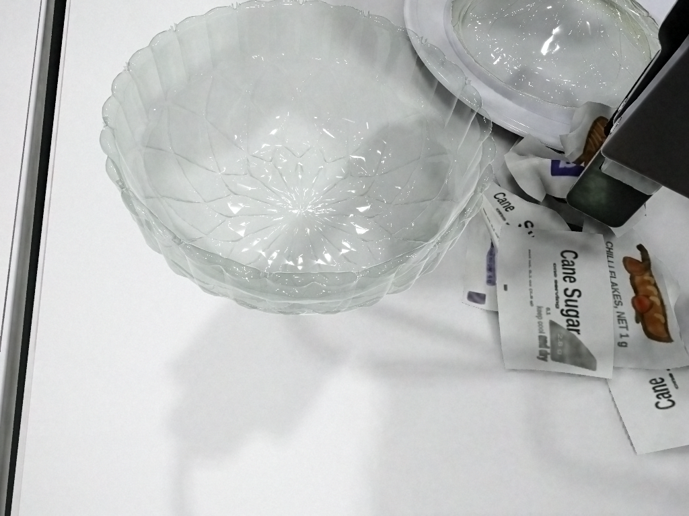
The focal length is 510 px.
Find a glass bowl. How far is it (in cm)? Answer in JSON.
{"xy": [328, 135], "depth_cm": 22.3}
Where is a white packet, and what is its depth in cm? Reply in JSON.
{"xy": [531, 158], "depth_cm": 20.8}
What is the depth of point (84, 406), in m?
0.162
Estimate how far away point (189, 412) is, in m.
0.165
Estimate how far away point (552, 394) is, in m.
0.182
